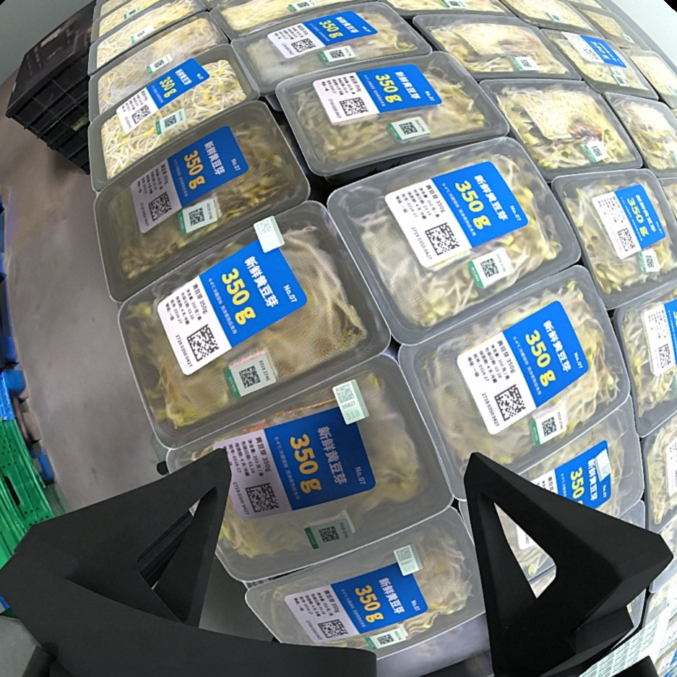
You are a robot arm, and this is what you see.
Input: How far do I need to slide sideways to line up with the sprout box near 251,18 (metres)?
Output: left 0.108
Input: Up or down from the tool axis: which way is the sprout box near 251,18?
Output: up
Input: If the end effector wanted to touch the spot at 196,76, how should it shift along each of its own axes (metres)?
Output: left 0.149, up 0.243, forward 0.221
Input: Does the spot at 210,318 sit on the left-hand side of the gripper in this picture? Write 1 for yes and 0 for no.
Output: 1
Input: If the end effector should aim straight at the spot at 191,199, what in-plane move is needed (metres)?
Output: left 0.121, up 0.105
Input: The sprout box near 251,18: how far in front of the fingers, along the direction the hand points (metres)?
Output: 0.264
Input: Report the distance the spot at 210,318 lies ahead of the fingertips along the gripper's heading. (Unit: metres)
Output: 0.115
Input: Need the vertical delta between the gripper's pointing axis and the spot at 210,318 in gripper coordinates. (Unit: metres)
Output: up 0.020
